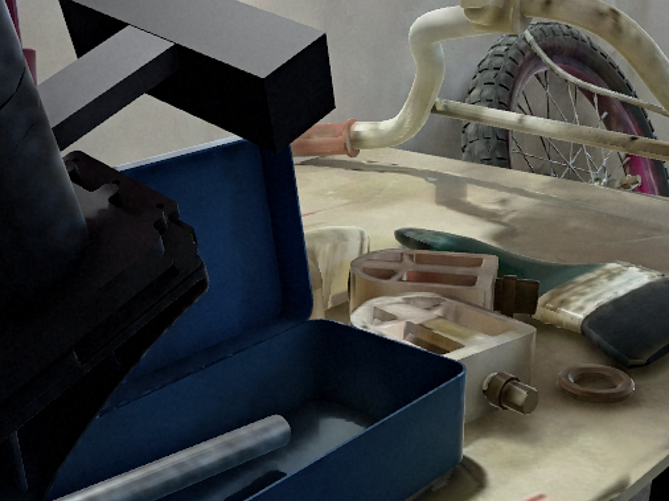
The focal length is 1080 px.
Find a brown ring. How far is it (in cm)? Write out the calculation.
Location: (604, 373)
Opposite edges: (556, 383), (632, 383)
Apparent size = 632 − 556 = 76 px
Physical size ≈ 3.6 cm
Distance = focal length × physical size / apparent size = 1080 × 3.6 / 76 = 51.2 cm
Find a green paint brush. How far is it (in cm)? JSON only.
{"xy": [649, 306], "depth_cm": 58.0}
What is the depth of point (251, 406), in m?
0.483
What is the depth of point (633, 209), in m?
0.796
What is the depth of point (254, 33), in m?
0.299
